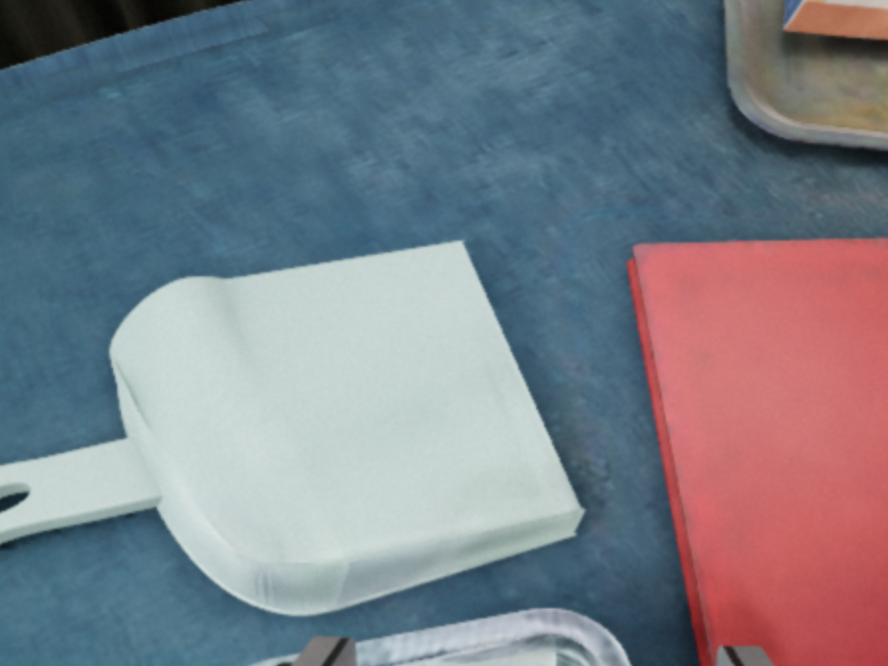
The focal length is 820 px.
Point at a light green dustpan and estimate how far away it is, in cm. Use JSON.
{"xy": [358, 496], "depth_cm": 26.9}
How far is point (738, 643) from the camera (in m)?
0.268
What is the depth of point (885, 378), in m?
0.318
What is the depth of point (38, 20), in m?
0.443
